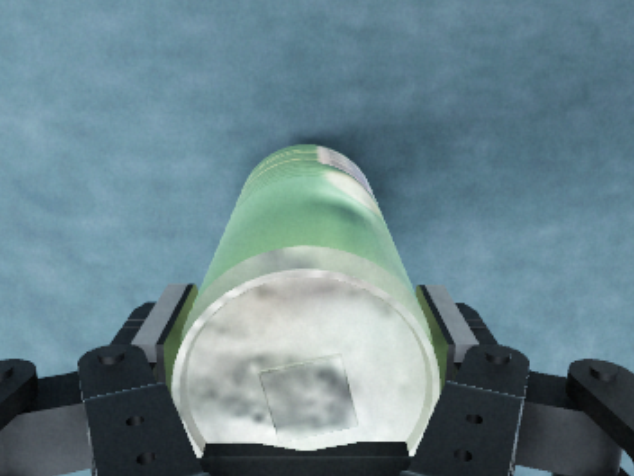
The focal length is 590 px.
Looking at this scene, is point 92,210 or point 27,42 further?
point 92,210

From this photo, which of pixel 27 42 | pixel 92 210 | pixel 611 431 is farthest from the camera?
pixel 92 210

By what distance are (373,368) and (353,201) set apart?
0.06 meters

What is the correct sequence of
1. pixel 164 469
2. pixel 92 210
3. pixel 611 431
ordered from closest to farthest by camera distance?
pixel 164 469, pixel 611 431, pixel 92 210

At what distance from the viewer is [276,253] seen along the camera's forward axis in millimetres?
125

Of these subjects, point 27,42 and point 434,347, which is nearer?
point 434,347

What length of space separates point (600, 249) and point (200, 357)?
0.21 metres

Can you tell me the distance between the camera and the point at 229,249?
143 mm

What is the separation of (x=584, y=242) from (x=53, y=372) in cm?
25.7

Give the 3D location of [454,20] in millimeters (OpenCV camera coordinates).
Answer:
(56, -88, 239)

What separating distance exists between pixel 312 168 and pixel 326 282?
0.09 meters

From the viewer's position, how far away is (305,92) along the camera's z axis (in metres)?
0.25

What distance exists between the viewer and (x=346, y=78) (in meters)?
0.24

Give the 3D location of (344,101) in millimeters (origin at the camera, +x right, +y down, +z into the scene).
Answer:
(12, -57, 247)

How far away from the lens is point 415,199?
26.0 cm

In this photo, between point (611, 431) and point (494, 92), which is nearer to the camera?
point (611, 431)

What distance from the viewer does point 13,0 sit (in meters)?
0.23

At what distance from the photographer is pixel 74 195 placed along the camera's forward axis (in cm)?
25.8

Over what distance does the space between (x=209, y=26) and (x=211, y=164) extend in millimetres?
56

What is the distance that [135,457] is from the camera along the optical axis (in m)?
0.08

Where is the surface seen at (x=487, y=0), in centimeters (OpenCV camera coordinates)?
(6.9, -9.6, 23.6)

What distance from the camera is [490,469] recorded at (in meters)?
0.07

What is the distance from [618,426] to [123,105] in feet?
0.72
